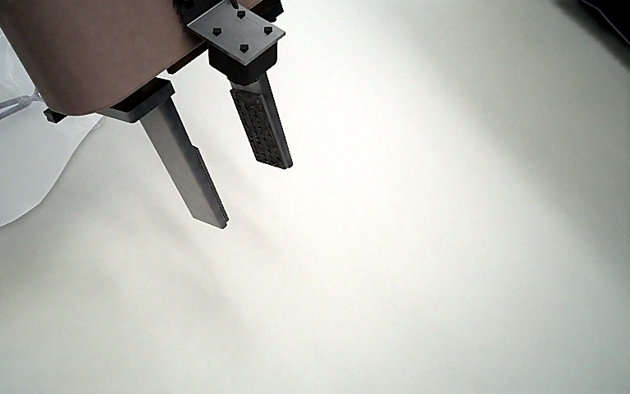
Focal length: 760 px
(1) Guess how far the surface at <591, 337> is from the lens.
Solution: About 0.472 m
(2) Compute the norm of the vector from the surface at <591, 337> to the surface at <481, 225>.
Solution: About 0.100 m
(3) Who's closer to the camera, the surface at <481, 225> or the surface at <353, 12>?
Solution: The surface at <481, 225>
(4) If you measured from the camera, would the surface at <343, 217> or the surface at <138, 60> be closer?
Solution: The surface at <138, 60>
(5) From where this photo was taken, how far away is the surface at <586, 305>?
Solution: About 0.485 m
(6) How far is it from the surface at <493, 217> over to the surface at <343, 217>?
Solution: About 0.104 m
